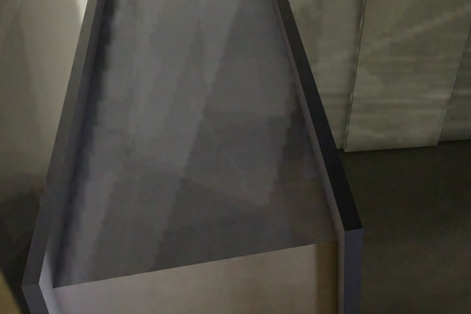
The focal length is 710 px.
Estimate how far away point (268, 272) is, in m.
0.08
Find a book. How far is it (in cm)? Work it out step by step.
Pixel: (200, 199)
Endpoints: (33, 235), (362, 235)
Size in the image = 362 - 33 = 329 px
Physical size ≈ 3.6 cm
Depth = focal length · physical size / size in the image = 710 · 3.6 / 329 = 7.8 cm
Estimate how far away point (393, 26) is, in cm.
46.6
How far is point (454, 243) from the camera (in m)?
0.50
